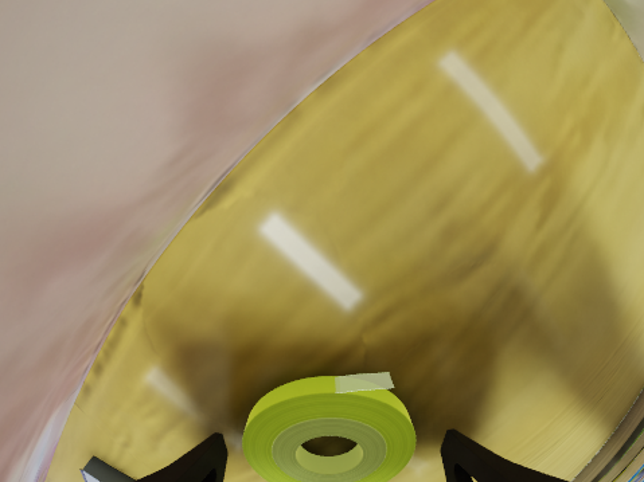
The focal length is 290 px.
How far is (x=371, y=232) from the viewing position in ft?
0.289

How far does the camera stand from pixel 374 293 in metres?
0.091

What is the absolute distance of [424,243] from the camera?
88 millimetres

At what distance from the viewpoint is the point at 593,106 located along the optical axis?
0.079 metres

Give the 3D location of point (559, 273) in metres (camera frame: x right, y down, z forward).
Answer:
(0.097, 0.013, 0.090)

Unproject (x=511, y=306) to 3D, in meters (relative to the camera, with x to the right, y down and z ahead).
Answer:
(0.072, 0.025, 0.092)

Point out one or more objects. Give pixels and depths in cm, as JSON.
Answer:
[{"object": "green tape roll", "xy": [304, 473], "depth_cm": 9.2}]

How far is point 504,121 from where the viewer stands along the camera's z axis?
0.082 meters

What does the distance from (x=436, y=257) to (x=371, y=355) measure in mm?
40

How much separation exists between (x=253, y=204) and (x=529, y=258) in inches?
3.93

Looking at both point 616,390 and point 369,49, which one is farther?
point 616,390

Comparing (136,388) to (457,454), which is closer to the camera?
(457,454)

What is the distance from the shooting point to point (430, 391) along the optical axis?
97 millimetres

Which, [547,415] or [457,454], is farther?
[547,415]

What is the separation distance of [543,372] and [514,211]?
0.265 ft

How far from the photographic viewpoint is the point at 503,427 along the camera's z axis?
0.102 meters

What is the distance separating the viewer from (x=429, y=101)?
0.081 meters
